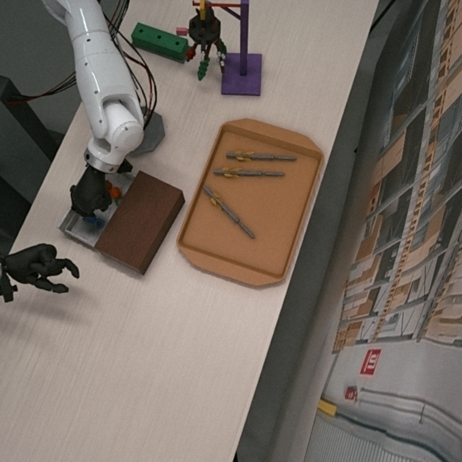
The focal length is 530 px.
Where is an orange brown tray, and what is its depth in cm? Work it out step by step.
Position in the image: (254, 201)
Edge pixels: (225, 276), (275, 125)
Apparent size = √((275 - 225)² + (276 - 125)²) = 159 px
Physical size ≈ 43.1 cm
Depth = focal length × physical size / apparent size = 530 × 43.1 / 159 = 143.7 cm
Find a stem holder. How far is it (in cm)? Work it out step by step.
Position in the image: (167, 46)
Edge pixels: (156, 54), (164, 31)
Apparent size = √((164 - 156)² + (54 - 31)²) = 24 px
Physical size ≈ 6.8 cm
Depth = focal length × physical size / apparent size = 530 × 6.8 / 24 = 150.2 cm
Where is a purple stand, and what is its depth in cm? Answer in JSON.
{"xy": [243, 77], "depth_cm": 148.4}
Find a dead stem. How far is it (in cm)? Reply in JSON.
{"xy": [272, 157], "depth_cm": 140.8}
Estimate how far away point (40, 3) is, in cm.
247.2
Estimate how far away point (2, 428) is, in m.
1.237
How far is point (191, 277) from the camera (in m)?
1.337
